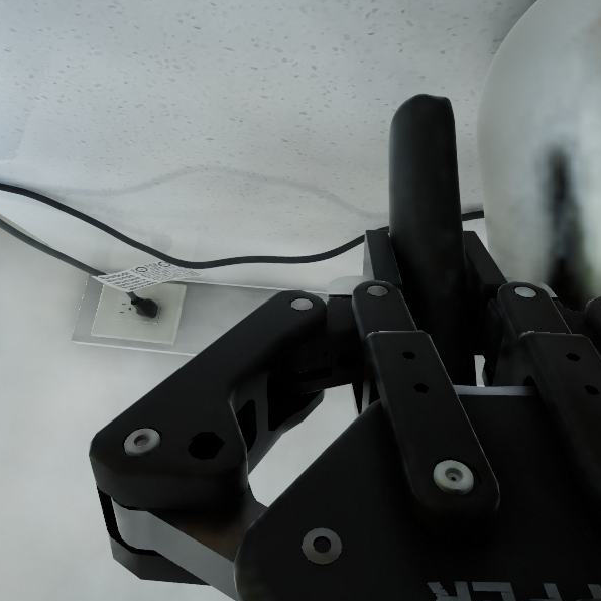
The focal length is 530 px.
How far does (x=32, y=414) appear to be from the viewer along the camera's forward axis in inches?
30.26

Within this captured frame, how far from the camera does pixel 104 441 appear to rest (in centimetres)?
8.4

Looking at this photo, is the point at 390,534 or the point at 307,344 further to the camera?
the point at 307,344

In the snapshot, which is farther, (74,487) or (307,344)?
(74,487)

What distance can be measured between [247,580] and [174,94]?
12.86 inches

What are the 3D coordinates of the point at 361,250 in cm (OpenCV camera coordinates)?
(6.5, -5.4, 56.2)

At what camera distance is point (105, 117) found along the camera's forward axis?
37.8 cm

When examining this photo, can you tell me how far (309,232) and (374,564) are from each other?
475 millimetres

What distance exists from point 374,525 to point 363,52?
0.263 m

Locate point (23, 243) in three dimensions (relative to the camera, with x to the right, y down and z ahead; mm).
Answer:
(-437, -91, 850)

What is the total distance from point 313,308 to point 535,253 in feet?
0.268

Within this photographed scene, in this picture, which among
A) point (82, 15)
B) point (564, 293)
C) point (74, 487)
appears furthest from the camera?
point (74, 487)

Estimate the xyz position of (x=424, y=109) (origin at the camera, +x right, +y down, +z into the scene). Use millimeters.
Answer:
(36, -55, 150)

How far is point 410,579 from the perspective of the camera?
2.67 inches

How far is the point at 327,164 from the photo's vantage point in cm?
39.9

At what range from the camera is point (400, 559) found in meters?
0.070

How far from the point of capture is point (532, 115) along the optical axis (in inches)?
6.41

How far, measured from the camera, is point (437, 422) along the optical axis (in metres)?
0.081

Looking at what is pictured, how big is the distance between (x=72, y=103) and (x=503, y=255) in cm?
31.9

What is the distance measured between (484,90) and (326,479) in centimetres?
17.1

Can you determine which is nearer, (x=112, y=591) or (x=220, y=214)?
(x=220, y=214)

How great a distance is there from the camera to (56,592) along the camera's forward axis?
2.292 ft

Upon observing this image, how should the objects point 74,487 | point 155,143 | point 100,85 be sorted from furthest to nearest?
1. point 74,487
2. point 155,143
3. point 100,85
